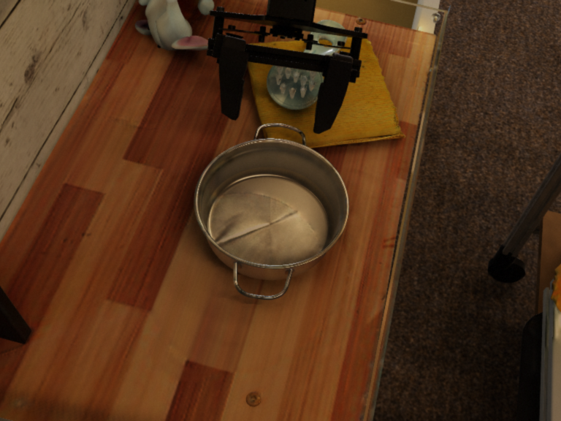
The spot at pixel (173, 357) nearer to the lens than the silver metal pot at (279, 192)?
yes
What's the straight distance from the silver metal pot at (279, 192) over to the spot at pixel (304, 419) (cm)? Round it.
15 centimeters
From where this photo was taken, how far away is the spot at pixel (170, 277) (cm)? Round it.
44 centimeters
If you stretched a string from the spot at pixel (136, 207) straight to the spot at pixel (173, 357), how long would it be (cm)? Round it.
11 centimeters
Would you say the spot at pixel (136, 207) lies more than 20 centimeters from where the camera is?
yes
